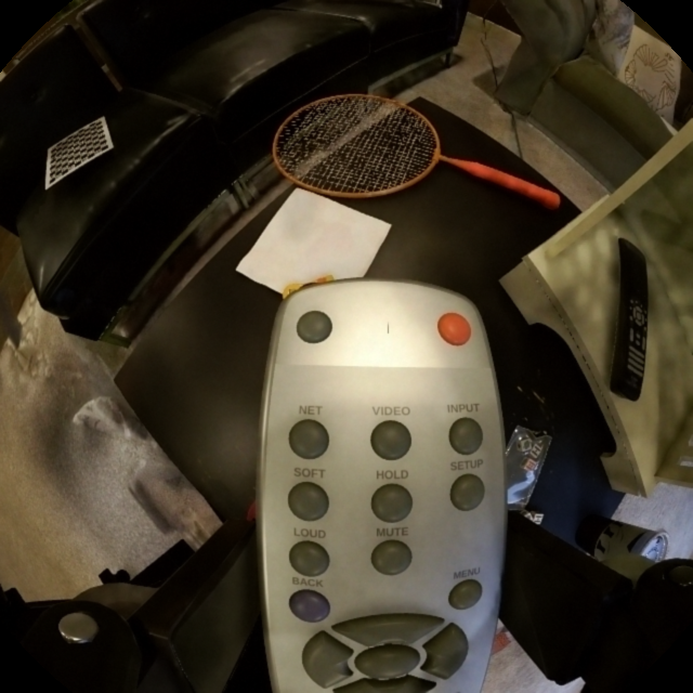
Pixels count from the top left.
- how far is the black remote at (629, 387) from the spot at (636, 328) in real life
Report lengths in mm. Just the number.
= 81
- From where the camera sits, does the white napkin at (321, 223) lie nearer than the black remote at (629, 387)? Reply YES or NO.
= NO
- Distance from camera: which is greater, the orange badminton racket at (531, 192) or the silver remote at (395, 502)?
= orange badminton racket
